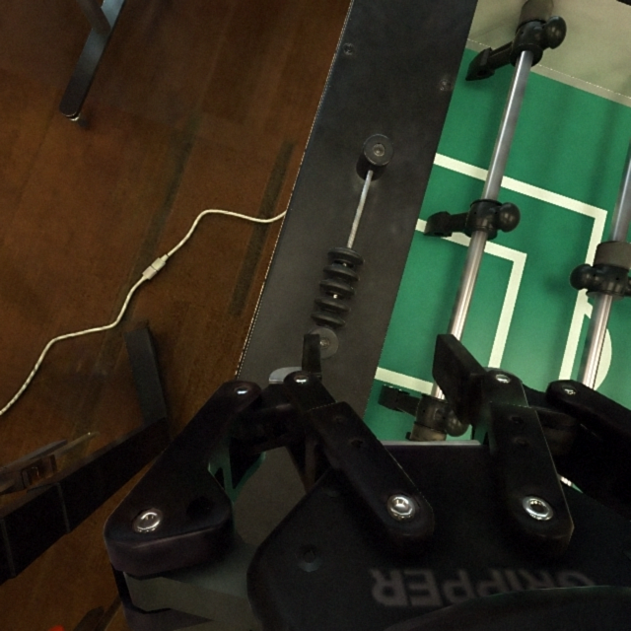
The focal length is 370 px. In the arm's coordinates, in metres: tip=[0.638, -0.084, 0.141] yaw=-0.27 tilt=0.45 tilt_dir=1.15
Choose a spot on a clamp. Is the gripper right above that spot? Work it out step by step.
Clamp: pixel (23, 478)
Going straight down, the gripper lands at: (335, 345)
Gap right in the image ≈ -0.290 m
Gap up in the image ≈ -0.131 m
Image right, in the arm's axes = (cos(yaw), sin(yaw)) = (cos(-0.27), sin(-0.27)) = (0.964, -0.267)
Image up, in the arm's axes = (-sin(yaw), cos(yaw)) = (0.267, 0.964)
Move = gap right × image right + gap up × image up = -0.290 × (0.964, -0.267) + (-0.131) × (0.267, 0.964) = (-0.315, -0.049) m
Goal = tip + move = (0.638, -0.084) + (-0.315, -0.049) = (0.323, -0.133) m
Length of the move = √((-0.315)² + (-0.049)²) = 0.319 m
Lined up (within 0.02 m)? 0.319 ≥ 0.02, so no
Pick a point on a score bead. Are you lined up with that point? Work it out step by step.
Score bead: pixel (338, 253)
Going straight down, the gripper lands at: (335, 345)
Gap right in the image ≈ 0.002 m
Gap up in the image ≈ 0.074 m
Image right, in the arm's axes = (cos(yaw), sin(yaw)) = (cos(-0.27), sin(-0.27)) = (0.964, -0.267)
Image up, in the arm's axes = (-sin(yaw), cos(yaw)) = (0.267, 0.964)
Move = gap right × image right + gap up × image up = 0.002 × (0.964, -0.267) + 0.074 × (0.267, 0.964) = (0.022, 0.071) m
Goal = tip + move = (0.638, -0.084) + (0.022, 0.071) = (0.660, -0.013) m
Length of the move = √(0.022² + 0.071²) = 0.074 m
Lined up (within 0.02 m)? 0.074 ≥ 0.02, so no
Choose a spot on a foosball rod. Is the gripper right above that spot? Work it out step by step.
Foosball rod: pixel (536, 35)
Going straight down, the gripper lands at: (335, 345)
Gap right in the image ≈ 0.220 m
Gap up in the image ≈ 0.326 m
Image right, in the arm's axes = (cos(yaw), sin(yaw)) = (cos(-0.27), sin(-0.27)) = (0.964, -0.267)
Image up, in the arm's axes = (-sin(yaw), cos(yaw)) = (0.267, 0.964)
Move = gap right × image right + gap up × image up = 0.220 × (0.964, -0.267) + 0.326 × (0.267, 0.964) = (0.299, 0.256) m
Goal = tip + move = (0.638, -0.084) + (0.299, 0.256) = (0.937, 0.172) m
Length of the move = √(0.299² + 0.256²) = 0.394 m
Lined up (within 0.02 m)? 0.394 ≥ 0.02, so no
